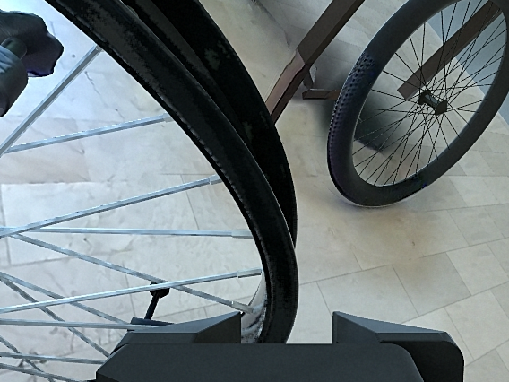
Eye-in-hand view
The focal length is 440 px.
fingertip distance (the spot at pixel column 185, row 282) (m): 0.056
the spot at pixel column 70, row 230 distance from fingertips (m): 0.111
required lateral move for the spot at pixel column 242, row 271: left
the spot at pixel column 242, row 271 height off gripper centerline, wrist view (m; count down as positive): -0.012
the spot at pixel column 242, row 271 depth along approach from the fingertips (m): 0.032
